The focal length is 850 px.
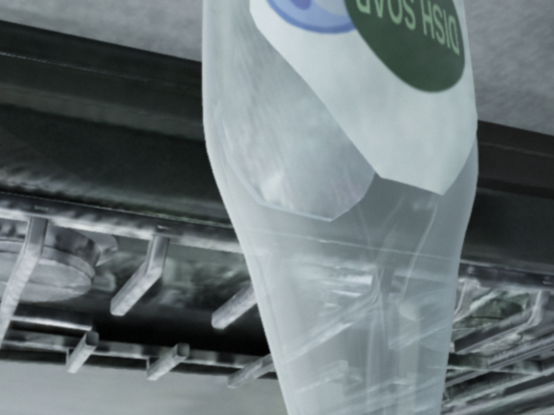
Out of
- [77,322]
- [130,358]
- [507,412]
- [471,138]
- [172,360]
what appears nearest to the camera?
[471,138]

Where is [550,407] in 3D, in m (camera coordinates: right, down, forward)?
(0.205, 0.151, 0.652)

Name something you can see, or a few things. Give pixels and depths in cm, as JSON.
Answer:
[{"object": "clear dish soap bottle", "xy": [302, 171], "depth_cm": 20.2}]

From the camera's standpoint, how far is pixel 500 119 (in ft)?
1.575

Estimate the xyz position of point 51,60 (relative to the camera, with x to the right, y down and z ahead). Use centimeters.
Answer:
(-10.7, -7.0, 40.1)

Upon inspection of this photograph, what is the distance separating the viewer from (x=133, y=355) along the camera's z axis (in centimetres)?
60.2

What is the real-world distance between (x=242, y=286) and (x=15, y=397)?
257 millimetres

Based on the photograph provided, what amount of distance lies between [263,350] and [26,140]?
401 millimetres

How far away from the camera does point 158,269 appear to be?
394 mm

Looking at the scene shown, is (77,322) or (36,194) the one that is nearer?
(36,194)

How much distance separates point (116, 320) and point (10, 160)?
11.99 inches

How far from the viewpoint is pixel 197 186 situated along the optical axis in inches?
15.68

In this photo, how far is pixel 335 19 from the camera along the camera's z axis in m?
0.217

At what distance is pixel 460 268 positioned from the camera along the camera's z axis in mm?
448

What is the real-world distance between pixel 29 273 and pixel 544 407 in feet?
1.402

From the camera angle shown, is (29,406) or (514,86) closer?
(514,86)

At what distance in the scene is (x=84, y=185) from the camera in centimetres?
37.6

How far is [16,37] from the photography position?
1.307 feet
